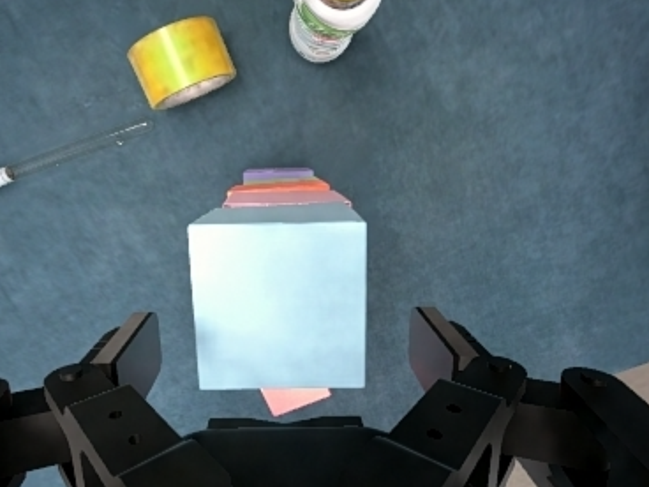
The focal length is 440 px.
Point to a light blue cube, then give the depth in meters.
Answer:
(279, 311), 0.170 meters

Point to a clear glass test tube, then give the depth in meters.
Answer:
(145, 124), 0.450 meters

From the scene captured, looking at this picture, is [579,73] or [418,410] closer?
[418,410]

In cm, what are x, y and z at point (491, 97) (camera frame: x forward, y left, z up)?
(50.2, -17.9, 15.9)

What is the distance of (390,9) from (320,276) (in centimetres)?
40.1

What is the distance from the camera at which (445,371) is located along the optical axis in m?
0.119

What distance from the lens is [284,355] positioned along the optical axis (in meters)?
0.174

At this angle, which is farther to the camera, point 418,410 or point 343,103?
point 343,103

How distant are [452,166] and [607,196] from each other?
0.613 ft

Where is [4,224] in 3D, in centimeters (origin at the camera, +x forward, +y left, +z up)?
(47.4, 37.6, 2.2)

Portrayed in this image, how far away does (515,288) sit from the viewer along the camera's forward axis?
560 mm

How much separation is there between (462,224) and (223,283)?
420 millimetres

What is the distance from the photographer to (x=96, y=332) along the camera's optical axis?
0.517 m

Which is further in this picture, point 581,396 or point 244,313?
point 244,313

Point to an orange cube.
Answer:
(325, 187)

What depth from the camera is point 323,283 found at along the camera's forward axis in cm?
16.9

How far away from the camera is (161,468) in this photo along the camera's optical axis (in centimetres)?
6.0

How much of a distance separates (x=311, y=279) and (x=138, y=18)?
41.6cm

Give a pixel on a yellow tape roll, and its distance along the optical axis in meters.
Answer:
(166, 52), 0.372 meters

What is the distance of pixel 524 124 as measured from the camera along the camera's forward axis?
0.513m

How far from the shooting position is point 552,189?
21.05 inches
